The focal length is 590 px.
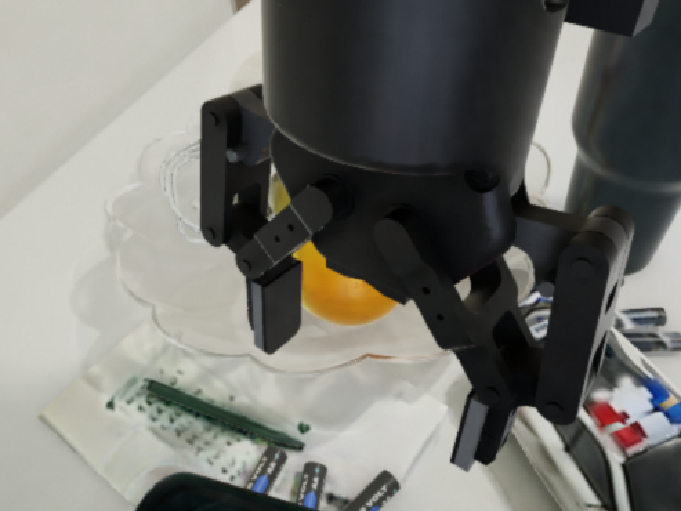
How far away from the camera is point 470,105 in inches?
4.97

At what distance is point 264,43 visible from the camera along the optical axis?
144 mm

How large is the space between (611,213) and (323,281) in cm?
22.5

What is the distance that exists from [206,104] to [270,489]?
0.228 m

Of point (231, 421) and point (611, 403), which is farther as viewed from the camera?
point (231, 421)

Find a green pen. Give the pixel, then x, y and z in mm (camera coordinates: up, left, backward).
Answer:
(225, 415), at (-98, 70, -365)

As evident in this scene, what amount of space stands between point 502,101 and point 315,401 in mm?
283

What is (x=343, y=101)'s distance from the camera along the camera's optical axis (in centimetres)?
12.8

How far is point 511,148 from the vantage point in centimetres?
14.1

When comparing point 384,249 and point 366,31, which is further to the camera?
point 384,249

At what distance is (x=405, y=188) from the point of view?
0.530 ft

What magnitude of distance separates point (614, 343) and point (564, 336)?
0.682 ft

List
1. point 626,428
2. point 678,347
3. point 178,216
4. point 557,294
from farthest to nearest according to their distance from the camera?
1. point 178,216
2. point 678,347
3. point 626,428
4. point 557,294

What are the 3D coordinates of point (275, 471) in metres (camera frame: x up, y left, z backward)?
(-0.123, 0.037, -0.336)

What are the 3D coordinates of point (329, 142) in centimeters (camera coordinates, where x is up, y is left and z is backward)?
(2.6, 0.2, -13.6)

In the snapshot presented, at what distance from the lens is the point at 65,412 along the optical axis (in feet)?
1.258

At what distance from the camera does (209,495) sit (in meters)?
0.285

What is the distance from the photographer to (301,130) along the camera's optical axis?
5.49 inches
